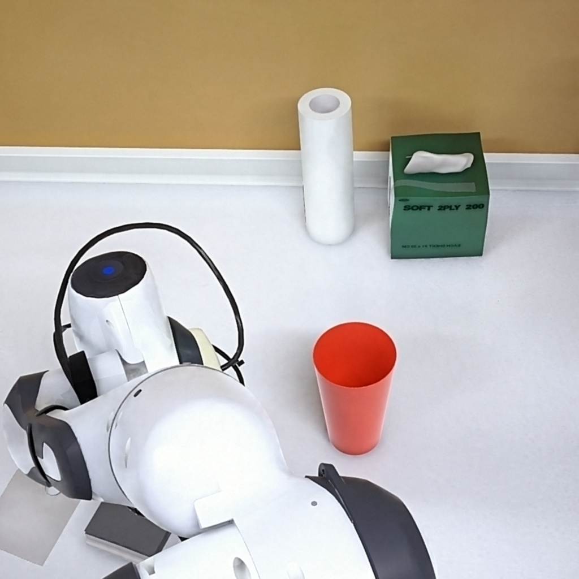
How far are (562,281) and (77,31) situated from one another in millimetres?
668

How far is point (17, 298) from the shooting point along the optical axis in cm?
162.1

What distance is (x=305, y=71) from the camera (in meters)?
1.611

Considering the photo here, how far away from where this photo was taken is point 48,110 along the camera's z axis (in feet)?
5.538

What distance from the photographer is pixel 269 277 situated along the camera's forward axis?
1627mm

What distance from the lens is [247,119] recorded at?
1.678m

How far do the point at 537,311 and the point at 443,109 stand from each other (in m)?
0.284

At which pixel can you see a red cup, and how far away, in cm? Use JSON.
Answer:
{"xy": [348, 375], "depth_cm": 144.4}

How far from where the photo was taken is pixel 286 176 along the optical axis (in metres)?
1.724

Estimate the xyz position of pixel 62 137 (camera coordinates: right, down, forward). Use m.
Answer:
(-0.300, -0.201, 1.723)

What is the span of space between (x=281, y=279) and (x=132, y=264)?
48.9 cm

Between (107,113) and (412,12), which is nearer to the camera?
(412,12)

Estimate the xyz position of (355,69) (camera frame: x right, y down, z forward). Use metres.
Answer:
(0.081, -0.271, 1.603)

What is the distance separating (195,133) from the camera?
1.703 metres

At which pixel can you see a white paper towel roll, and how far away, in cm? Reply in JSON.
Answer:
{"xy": [328, 169], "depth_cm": 155.1}

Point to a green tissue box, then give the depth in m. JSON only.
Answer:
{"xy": [424, 200], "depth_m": 1.551}

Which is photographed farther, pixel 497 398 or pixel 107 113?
pixel 107 113

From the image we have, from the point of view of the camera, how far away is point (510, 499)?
141.0cm

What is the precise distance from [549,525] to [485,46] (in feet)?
1.876

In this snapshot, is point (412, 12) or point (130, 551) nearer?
point (130, 551)
